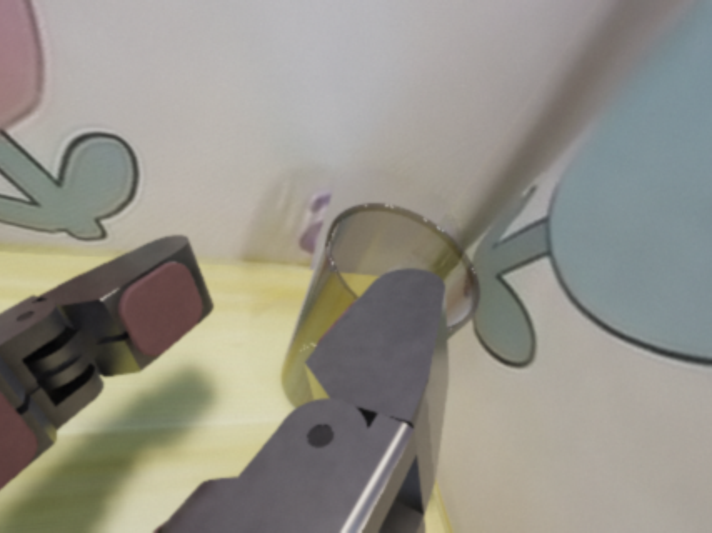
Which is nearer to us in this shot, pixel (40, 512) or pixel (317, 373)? pixel (317, 373)
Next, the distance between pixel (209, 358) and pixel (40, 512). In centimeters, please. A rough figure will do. 11 centimetres
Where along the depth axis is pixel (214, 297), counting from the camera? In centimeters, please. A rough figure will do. 31 centimetres
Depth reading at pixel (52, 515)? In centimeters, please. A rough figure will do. 20 centimetres
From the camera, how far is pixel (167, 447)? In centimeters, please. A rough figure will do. 24 centimetres
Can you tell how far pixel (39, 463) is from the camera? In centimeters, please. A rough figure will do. 21 centimetres
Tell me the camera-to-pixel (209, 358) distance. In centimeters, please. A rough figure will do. 28 centimetres
